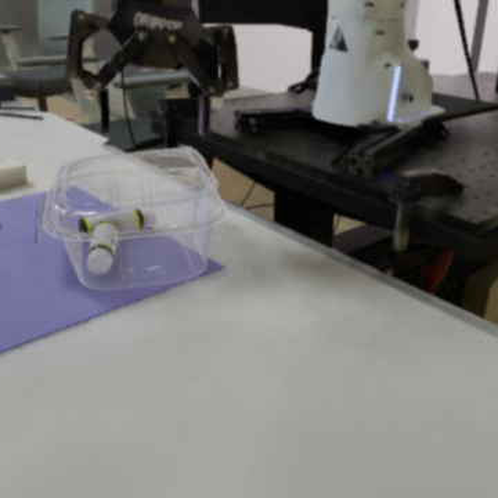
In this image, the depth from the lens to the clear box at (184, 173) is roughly 52.9 centimetres.
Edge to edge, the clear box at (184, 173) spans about 17.2 centimetres.
